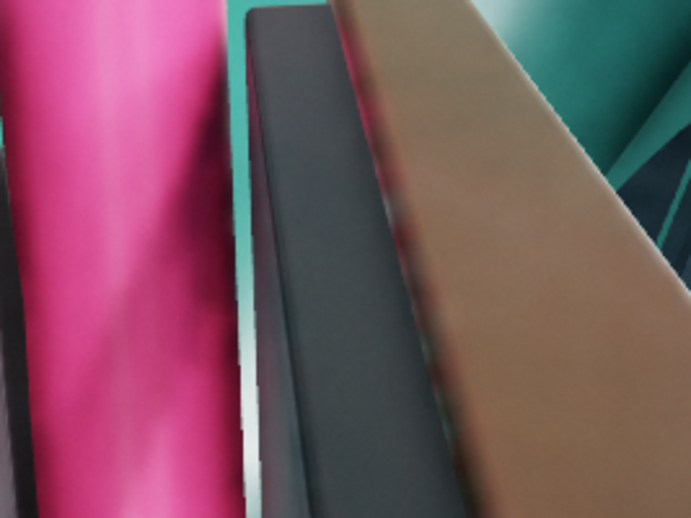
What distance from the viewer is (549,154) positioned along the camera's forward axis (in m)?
0.048

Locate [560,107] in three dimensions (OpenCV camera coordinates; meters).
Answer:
(0.028, -0.019, 0.233)

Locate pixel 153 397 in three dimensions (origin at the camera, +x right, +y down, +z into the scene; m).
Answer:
(-0.007, 0.005, 0.064)

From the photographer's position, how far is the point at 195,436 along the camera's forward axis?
0.214 ft

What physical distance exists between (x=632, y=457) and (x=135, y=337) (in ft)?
0.103

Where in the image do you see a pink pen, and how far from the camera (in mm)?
(107, 63), 60 mm

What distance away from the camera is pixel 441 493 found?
35 mm

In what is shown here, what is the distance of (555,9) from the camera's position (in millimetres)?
230

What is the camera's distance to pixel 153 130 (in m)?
0.061

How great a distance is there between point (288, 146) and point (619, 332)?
0.048ft

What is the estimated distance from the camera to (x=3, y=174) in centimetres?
6.4

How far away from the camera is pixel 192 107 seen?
62 mm

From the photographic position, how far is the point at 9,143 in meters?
0.063
